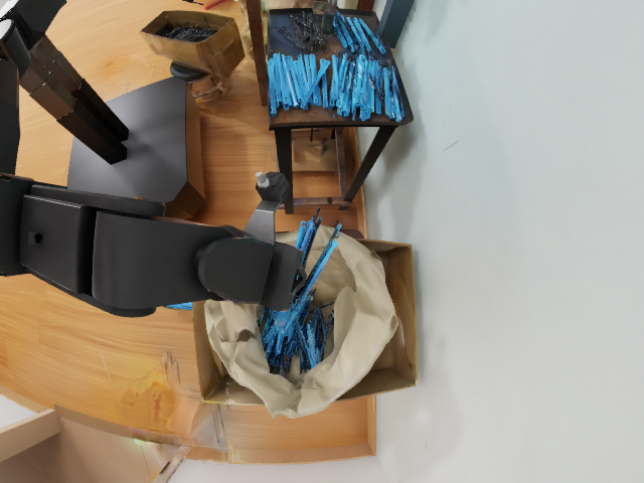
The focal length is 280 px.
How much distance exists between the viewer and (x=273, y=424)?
976 mm

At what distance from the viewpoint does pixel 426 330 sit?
1.831 ft

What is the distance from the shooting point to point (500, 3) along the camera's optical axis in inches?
8.72

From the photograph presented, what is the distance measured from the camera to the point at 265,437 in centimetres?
96.1

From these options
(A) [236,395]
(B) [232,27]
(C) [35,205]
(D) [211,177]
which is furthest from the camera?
(D) [211,177]

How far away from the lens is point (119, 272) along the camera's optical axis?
5.44 inches

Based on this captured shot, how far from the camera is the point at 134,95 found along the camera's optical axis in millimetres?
917

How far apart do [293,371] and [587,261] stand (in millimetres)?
581

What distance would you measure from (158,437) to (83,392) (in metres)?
0.472

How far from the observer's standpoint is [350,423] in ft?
3.292

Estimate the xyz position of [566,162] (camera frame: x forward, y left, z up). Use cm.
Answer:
(20.1, -25.0, 8.1)

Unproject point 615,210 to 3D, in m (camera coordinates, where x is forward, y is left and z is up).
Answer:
(0.147, -0.257, 0.027)

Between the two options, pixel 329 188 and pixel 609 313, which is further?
pixel 329 188

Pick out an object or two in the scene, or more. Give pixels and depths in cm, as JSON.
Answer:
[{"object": "cardboard box", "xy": [225, 49], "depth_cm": 91.2}, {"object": "blue strips", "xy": [346, 102], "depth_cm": 48.7}]

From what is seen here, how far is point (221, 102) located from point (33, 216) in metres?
1.298

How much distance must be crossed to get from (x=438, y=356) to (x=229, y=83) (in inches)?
58.02

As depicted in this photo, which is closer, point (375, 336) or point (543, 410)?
point (543, 410)

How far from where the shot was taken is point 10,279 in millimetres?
922
